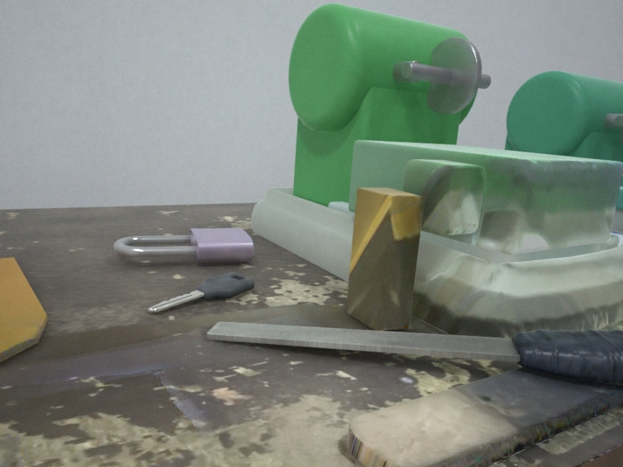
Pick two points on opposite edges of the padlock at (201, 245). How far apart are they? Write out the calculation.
Actual size ≈ 10.5 cm
Edges: (113, 247), (253, 244)
Size in pixels = √((253 - 113)² + (247 - 244)²) = 140 px
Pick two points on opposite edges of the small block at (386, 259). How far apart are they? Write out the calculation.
Actual size ≈ 4.1 cm
Edges: (351, 256), (416, 262)
Size in pixels = √((416 - 351)² + (262 - 256)²) = 65 px
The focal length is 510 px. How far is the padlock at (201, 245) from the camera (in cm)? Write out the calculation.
Distance from the camera = focal length · actual size / size in pixels = 510 · 10.5 / 140 = 38.2 cm
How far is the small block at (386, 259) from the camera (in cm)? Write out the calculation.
Distance from the camera = focal length · actual size / size in pixels = 510 · 4.1 / 65 = 32.2 cm
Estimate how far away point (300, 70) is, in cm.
44.6
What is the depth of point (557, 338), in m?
0.245
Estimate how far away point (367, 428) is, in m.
0.189
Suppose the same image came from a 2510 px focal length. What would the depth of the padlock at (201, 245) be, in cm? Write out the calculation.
Distance from the camera = focal length · actual size / size in pixels = 2510 · 10.5 / 140 = 188.2 cm
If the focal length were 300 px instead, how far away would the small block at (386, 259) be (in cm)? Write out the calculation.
Distance from the camera = focal length · actual size / size in pixels = 300 · 4.1 / 65 = 18.9 cm
